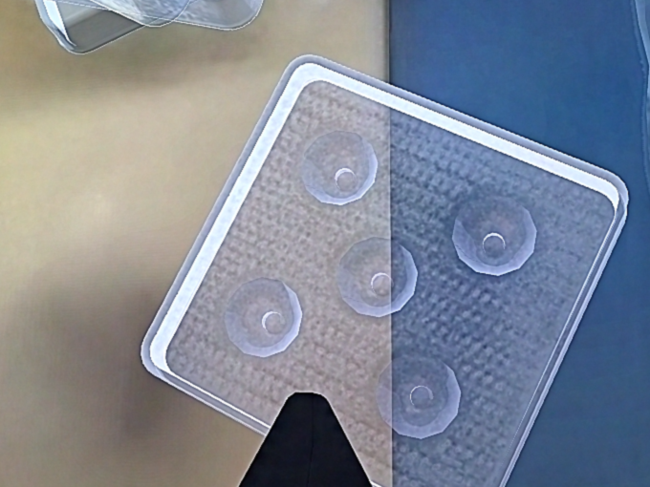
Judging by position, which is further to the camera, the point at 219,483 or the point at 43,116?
the point at 43,116

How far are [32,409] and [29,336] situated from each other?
0.022 metres

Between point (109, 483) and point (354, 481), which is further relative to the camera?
point (109, 483)

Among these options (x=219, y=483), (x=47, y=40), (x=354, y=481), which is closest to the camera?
(x=354, y=481)

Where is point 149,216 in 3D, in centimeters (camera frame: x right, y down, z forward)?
(-5.3, -0.8, 26.1)

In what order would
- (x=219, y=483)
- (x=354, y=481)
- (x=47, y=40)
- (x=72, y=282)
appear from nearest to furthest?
(x=354, y=481)
(x=219, y=483)
(x=72, y=282)
(x=47, y=40)

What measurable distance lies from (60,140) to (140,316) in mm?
65

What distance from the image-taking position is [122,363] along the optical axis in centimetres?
25.2

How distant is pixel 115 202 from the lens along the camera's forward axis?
0.264 metres

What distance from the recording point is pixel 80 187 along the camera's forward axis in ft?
0.877

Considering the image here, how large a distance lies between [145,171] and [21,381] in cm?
7.3

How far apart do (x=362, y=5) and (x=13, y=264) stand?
0.441ft

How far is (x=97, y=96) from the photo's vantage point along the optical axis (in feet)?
0.896

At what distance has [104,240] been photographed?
0.262m

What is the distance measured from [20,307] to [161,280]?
4.6cm

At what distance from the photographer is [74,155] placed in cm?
27.0

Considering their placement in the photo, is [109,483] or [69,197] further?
[69,197]

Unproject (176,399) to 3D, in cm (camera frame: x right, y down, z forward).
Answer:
(-4.3, 4.5, 24.7)

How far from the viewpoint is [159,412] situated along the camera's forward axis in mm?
247

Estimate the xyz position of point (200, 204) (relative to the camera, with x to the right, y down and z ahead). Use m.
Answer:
(-0.038, -0.012, 0.259)

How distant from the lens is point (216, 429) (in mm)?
243

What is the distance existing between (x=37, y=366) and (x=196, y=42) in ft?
0.365

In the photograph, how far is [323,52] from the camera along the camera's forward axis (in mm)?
262
